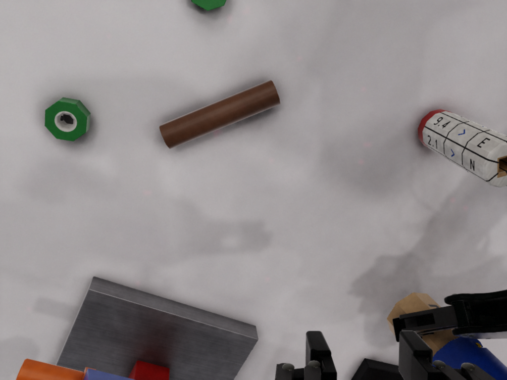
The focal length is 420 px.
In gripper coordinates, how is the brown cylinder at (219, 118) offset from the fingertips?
Left: 0.070 m, then up: 0.110 m, then forward: 0.116 m
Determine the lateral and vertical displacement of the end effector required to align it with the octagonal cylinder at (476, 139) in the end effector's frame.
Right: 0.094 m, then up: 0.094 m
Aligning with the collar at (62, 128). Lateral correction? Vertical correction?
Left: 0.174 m, then up: 0.102 m
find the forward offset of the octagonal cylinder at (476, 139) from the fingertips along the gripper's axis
0.093 m
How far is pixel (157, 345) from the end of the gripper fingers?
0.226 m
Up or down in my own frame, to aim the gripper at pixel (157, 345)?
Down
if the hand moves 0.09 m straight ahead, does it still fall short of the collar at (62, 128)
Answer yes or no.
Yes
